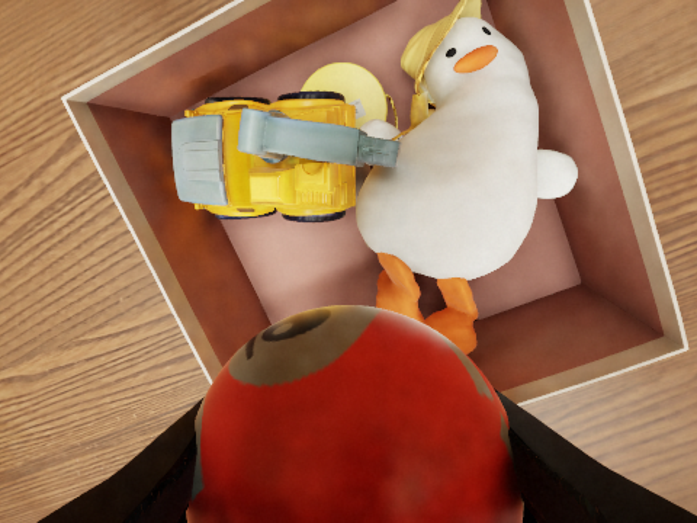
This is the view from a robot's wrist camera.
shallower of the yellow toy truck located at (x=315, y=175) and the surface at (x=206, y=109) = The yellow toy truck located at (x=315, y=175)
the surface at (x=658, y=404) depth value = 28 cm
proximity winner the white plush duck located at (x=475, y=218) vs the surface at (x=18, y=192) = The white plush duck located at (x=475, y=218)
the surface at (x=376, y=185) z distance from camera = 19 cm
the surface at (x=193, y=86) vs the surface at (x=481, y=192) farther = The surface at (x=193, y=86)
